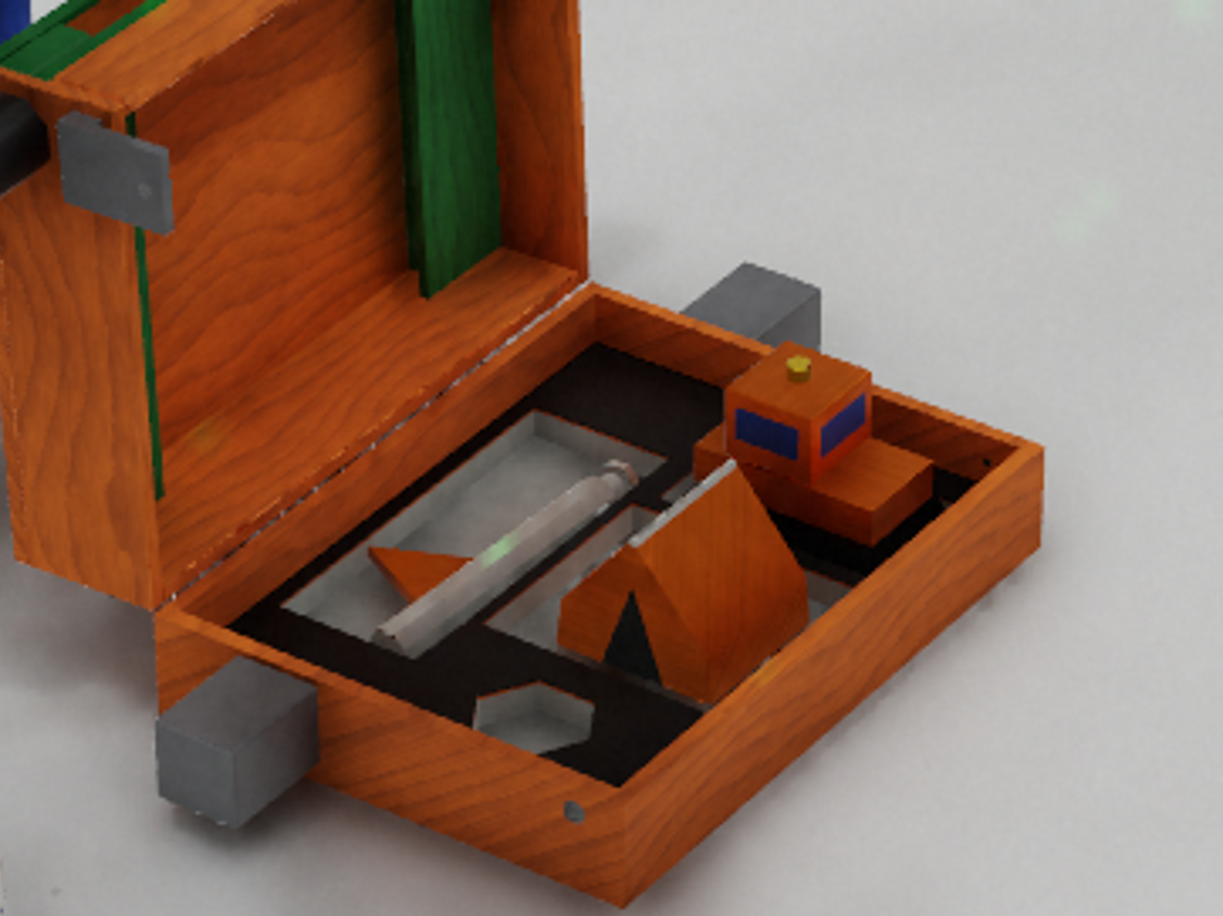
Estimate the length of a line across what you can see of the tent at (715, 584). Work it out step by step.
Actual size ≈ 3.4 cm
Endpoints: (615, 669), (780, 531)
Size in the image = √((780 − 615)² + (669 − 531)²) = 215 px
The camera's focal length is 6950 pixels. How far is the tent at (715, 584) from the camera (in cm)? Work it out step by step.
Depth = focal length × actual size ÷ size in the image = 6950 × 3.4 ÷ 215 = 109.9 cm
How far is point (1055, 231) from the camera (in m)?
1.196
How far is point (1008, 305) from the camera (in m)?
1.176
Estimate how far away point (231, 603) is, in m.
1.081
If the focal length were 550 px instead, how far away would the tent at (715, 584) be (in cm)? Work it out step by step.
Depth = focal length × actual size ÷ size in the image = 550 × 3.4 ÷ 215 = 8.7 cm
